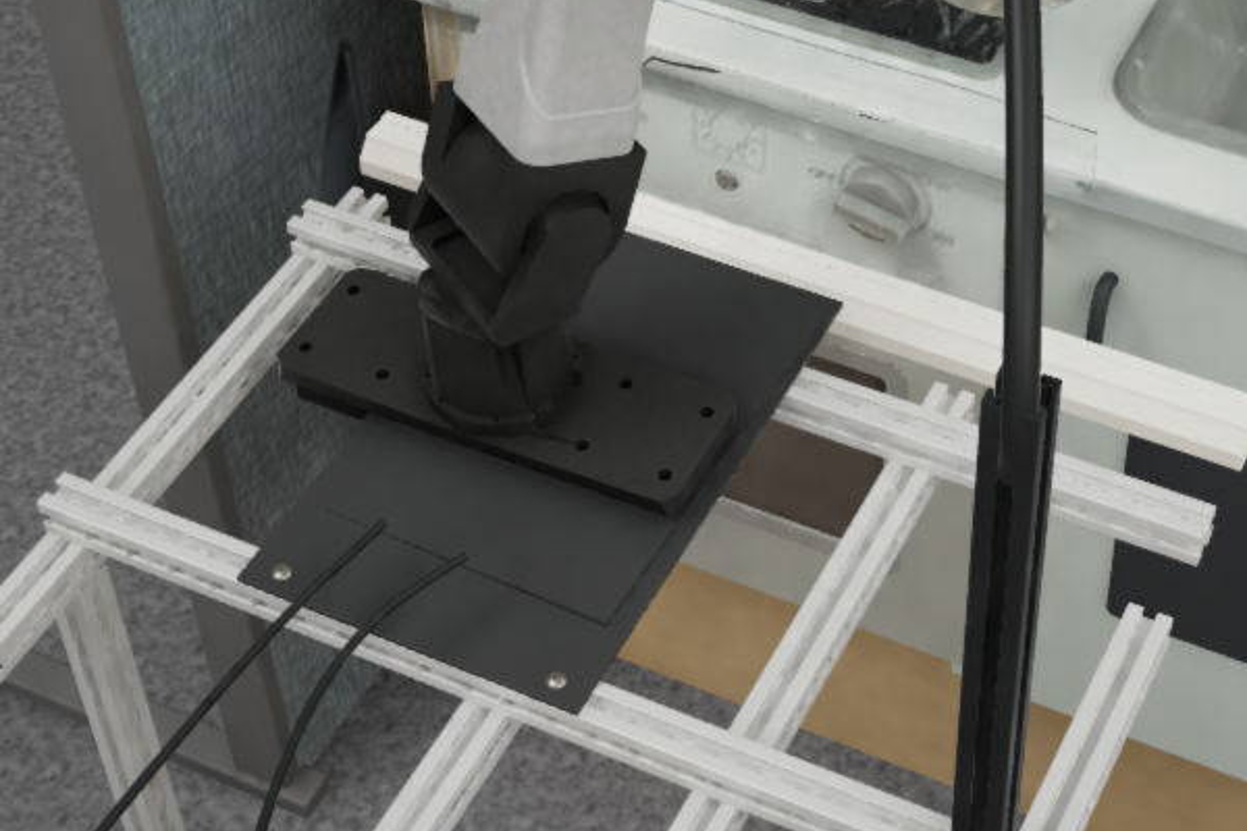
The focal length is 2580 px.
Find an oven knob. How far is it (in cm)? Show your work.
Position in the image: (863, 206)
Edge pixels: (846, 181), (912, 226)
Size in the image = √((912 − 846)² + (226 − 181)²) = 80 px
Actual size ≈ 4.1 cm
Distance = focal length × actual size ÷ size in the image = 2580 × 4.1 ÷ 80 = 132.2 cm
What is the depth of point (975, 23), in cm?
134.0
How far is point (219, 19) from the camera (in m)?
1.386
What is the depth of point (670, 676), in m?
1.833
